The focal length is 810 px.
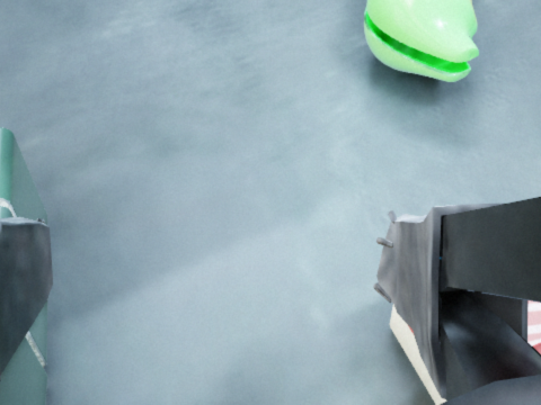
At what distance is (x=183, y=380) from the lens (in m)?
0.187

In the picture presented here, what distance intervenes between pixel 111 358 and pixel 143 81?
3.65 inches

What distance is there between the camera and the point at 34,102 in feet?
0.796

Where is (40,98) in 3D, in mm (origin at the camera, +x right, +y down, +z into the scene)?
(-69, -31, 244)

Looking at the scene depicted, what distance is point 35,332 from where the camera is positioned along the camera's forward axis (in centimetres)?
18.1

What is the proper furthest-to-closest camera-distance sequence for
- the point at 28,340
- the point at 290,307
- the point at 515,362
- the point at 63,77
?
the point at 63,77
the point at 290,307
the point at 28,340
the point at 515,362

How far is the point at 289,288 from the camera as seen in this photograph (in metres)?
0.201

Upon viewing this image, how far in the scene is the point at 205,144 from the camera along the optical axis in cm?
23.1

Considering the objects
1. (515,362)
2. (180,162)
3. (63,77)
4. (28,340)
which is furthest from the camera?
(63,77)

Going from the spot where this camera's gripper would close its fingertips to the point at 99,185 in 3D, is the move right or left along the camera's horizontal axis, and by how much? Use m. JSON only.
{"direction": "left", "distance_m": 0.037}

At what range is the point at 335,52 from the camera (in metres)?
0.253

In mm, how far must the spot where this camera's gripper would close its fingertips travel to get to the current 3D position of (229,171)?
92

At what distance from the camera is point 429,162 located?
0.737ft

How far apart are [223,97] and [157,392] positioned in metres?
0.095

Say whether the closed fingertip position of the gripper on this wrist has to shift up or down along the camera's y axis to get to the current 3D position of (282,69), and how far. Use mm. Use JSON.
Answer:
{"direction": "up", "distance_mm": 46}

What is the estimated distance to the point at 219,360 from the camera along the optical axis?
0.622 feet

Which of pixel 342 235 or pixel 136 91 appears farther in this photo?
pixel 136 91

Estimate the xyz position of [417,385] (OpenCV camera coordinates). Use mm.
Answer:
(34, 42, 185)

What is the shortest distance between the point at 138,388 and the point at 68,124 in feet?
0.289

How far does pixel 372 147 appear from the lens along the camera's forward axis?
0.228m

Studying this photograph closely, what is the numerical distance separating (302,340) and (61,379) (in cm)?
5.7

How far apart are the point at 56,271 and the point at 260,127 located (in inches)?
2.79

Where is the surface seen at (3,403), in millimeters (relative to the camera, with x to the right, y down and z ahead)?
(-50, 38, 152)

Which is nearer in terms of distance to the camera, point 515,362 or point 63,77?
point 515,362

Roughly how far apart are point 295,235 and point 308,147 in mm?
31

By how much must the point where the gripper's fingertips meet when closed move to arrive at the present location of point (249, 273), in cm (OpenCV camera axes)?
(0.4, 1.3, 7.0)

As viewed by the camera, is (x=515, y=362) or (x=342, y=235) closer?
(x=515, y=362)
